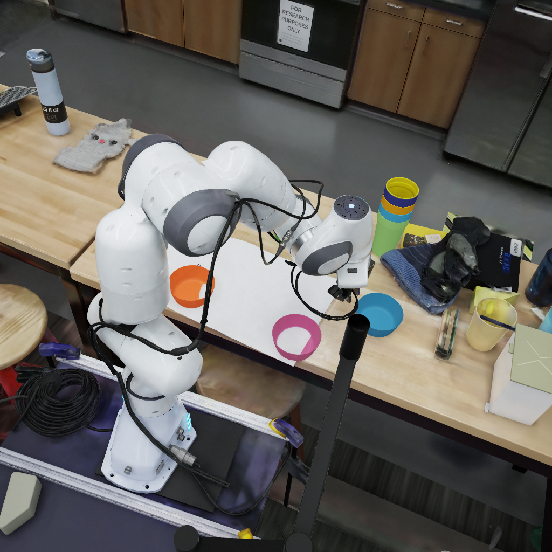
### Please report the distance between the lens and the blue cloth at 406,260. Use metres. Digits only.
1.58

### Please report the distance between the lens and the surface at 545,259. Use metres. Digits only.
1.46

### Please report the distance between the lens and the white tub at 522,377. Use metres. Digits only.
1.21

